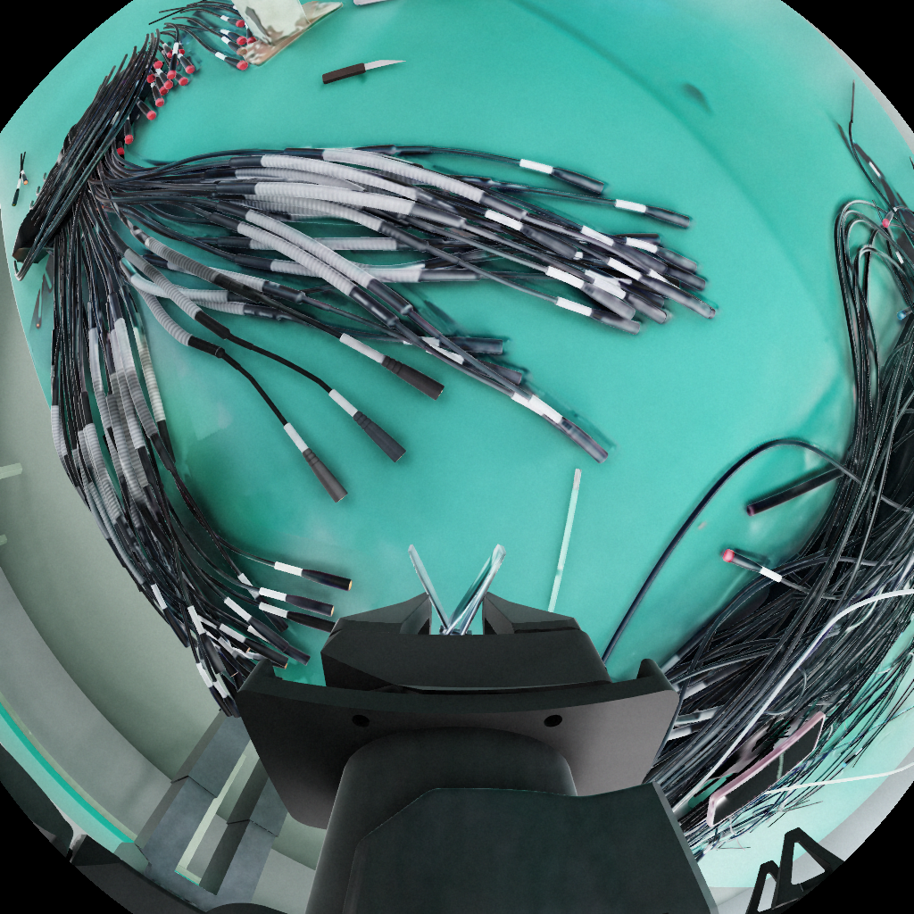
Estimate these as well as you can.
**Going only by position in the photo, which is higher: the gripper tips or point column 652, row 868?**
The gripper tips.

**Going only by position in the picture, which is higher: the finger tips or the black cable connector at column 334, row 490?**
The black cable connector at column 334, row 490.

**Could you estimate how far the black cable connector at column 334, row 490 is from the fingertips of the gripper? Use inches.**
Approximately 3.8 inches.

